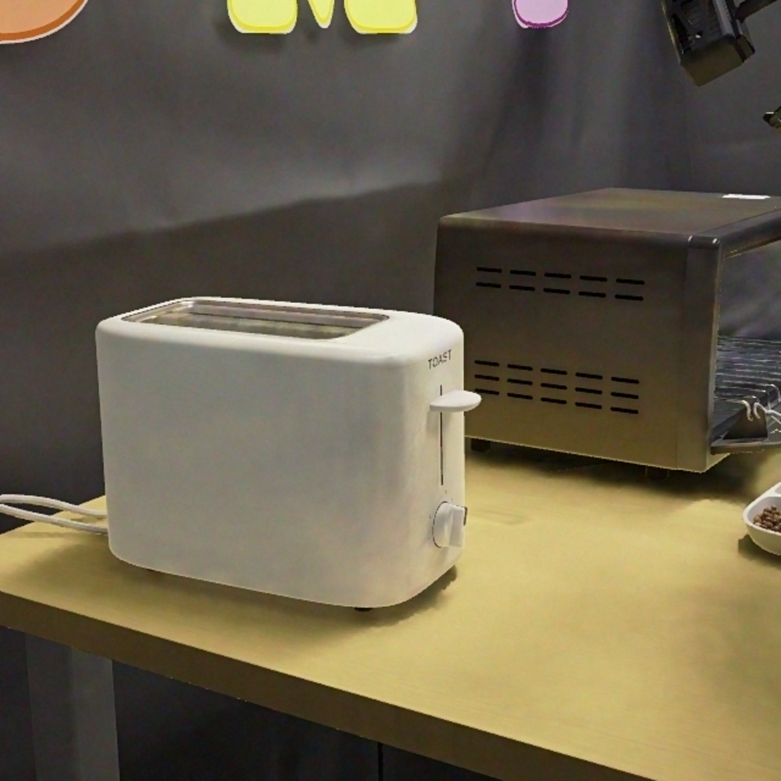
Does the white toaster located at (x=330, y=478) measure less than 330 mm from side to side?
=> Yes.
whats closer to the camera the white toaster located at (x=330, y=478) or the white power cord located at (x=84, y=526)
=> The white toaster.
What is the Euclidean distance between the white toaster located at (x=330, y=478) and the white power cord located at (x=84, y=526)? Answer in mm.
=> Approximately 255 mm.
